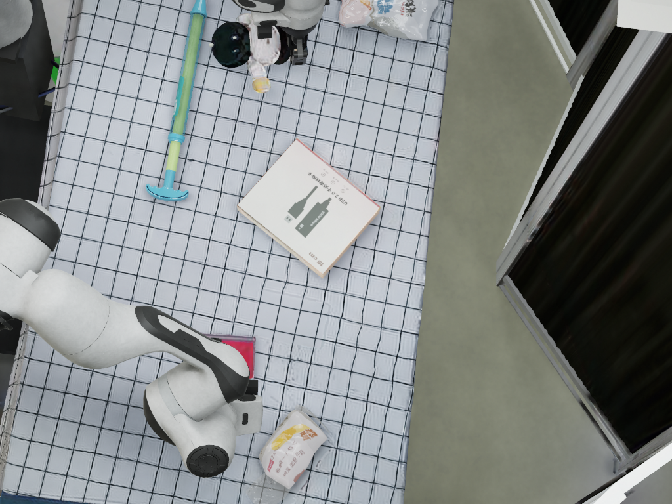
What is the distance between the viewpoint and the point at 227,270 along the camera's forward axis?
3323 millimetres

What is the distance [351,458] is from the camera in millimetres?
3247

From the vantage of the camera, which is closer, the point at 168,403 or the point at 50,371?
the point at 168,403

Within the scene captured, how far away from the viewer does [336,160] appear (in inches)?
133.66

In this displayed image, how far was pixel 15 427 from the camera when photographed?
10.559 feet

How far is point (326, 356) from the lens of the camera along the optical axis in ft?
10.806

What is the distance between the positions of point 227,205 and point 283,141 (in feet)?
0.544

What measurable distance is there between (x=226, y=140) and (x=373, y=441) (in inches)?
24.93

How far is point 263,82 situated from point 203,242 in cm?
31.7

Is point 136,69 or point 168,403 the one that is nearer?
point 168,403

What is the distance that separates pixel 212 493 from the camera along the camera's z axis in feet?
10.538

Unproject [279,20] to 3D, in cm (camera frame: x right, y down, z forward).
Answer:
(-9.9, -40.6, 315.1)

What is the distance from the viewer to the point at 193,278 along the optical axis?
3314 millimetres

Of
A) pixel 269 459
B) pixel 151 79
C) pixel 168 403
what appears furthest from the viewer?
pixel 151 79

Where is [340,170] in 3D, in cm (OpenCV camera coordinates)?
(0.9, -15.4, 339.0)

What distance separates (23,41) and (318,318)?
77.7cm

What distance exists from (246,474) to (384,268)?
18.17 inches

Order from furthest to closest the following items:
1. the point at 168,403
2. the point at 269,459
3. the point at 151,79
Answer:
the point at 151,79 → the point at 269,459 → the point at 168,403

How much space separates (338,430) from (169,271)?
16.88 inches

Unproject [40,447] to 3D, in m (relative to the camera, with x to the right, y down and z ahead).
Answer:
(-0.530, 0.351, 3.212)

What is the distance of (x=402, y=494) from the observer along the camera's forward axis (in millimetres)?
3237

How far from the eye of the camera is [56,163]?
3354mm

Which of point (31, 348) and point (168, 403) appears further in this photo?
point (31, 348)
